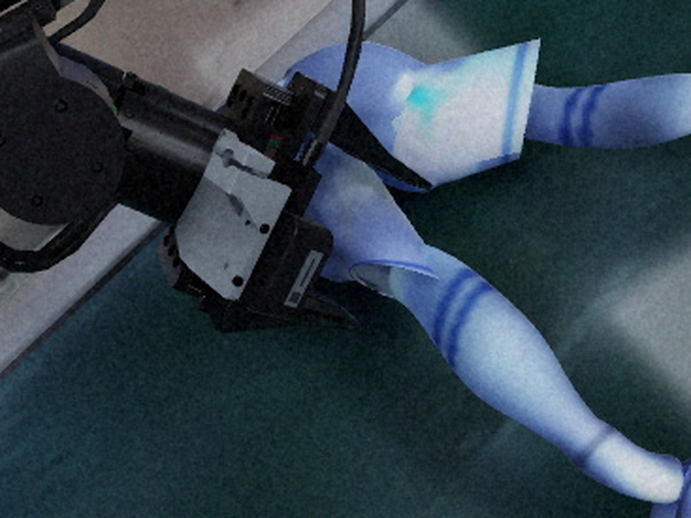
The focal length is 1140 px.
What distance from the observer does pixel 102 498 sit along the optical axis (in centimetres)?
59.2

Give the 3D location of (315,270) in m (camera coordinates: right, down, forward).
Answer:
(-0.012, 0.005, 0.465)

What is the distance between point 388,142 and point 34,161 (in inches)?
9.04

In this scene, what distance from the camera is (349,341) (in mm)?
610

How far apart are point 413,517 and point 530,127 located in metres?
0.20

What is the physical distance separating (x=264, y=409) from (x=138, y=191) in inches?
6.03

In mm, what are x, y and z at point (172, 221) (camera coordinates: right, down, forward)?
(-80, -17, 523)

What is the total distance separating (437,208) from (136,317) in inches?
7.03

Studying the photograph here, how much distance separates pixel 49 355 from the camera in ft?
2.09

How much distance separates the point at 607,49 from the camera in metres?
0.67

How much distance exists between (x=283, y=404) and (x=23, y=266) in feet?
0.59

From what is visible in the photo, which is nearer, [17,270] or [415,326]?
[17,270]

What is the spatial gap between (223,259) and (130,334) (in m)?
0.19

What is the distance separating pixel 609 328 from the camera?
589 millimetres

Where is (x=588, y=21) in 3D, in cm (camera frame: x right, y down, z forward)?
(13.7, -13.5, 67.7)

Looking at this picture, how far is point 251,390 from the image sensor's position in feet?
1.99

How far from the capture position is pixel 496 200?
2.079 ft

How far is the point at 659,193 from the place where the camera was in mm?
619

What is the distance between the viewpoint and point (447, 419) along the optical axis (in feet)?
1.91
